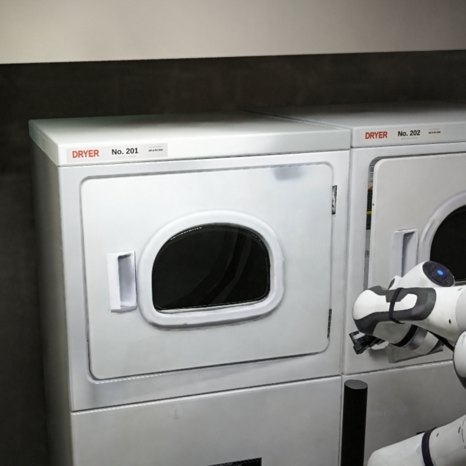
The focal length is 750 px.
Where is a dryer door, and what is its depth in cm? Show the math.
Location: (201, 233)
Edge pixels: (84, 279), (330, 263)
Size in pixels = sqrt((330 - 84)**2 + (279 - 263)**2) = 247 px
Actual size ~ 58.5 cm
Distance = focal length * actual size / size in pixels = 750 * 58.5 / 247 = 177.6 cm
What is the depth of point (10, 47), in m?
1.49
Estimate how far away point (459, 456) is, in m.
1.16
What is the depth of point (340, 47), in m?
1.66
